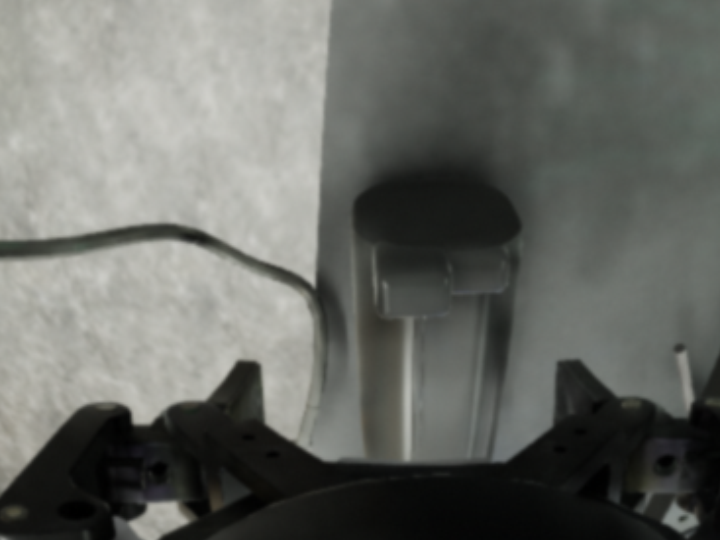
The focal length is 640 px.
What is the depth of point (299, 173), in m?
1.058
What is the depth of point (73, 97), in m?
0.962
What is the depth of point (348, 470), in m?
0.110
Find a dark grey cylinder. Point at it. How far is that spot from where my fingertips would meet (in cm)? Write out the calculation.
Where the fingertips would meet: at (409, 381), depth ≈ 19.1 cm
Dark grey cylinder: at (463, 311), depth ≈ 16.4 cm
Ahead = object depth - fingertip depth = 16.4 - 19.1 = -2.7 cm
Right of the fingertips ≈ 1.4 cm
Down from the fingertips ≈ -2.7 cm
Distance = √(ahead² + right² + down²) = √((-2.7)² + 1.4² + (-2.7)²) = 4.1 cm
